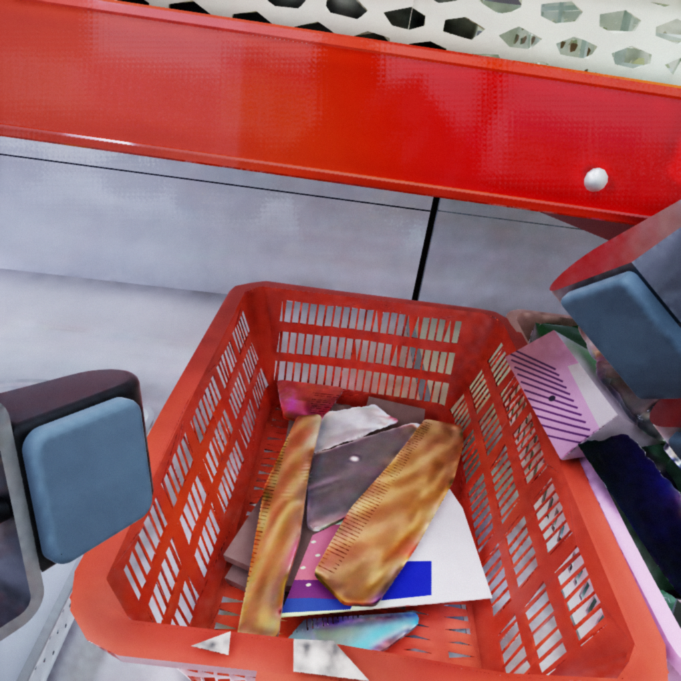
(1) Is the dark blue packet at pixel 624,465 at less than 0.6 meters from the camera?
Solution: Yes.
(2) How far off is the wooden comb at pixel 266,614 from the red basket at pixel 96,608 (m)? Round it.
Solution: 0.13 meters.
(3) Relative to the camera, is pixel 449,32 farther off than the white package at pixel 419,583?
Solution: No.
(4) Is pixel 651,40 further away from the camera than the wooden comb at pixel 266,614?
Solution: No.
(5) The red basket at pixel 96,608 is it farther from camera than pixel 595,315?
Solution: Yes.
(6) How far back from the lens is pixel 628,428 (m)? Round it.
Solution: 0.36 meters.
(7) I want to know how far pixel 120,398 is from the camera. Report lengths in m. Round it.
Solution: 0.09 meters.
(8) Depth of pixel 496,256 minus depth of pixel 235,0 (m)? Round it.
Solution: 0.57 meters.
